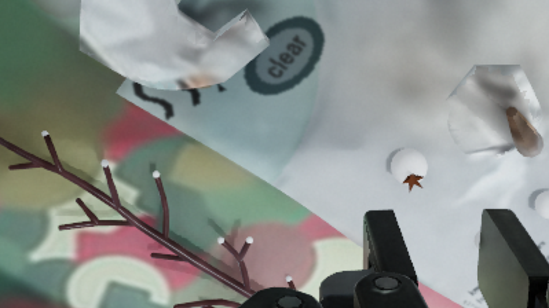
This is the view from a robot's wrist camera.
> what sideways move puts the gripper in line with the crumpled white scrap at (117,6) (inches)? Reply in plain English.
Should be 3.5 in left.
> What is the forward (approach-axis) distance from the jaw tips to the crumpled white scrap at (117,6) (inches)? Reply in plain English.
Around 1.8 in to go.
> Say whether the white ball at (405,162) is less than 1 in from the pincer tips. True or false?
false
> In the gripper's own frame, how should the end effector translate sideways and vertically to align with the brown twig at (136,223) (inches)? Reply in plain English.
Shift 3.6 in left and 0.9 in down.
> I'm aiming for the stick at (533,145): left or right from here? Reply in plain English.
Right, that's it.
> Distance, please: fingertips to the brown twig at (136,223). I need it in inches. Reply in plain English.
4.5 in, roughly.
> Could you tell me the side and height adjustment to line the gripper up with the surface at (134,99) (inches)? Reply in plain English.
About 3.4 in left and 0.9 in up.
